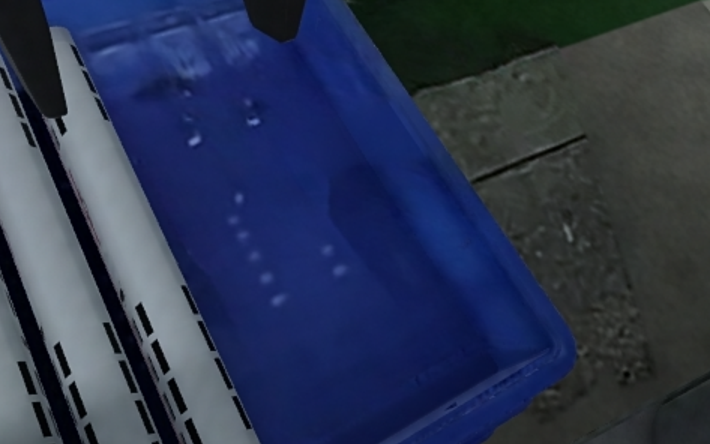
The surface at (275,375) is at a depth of 0.448 meters.
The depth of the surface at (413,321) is 0.481 meters.
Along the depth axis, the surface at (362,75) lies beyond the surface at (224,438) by 0.104 meters.
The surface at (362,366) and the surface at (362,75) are 0.182 meters apart.
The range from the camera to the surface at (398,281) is 0.491 meters.
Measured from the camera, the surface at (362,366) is 0.462 meters away.
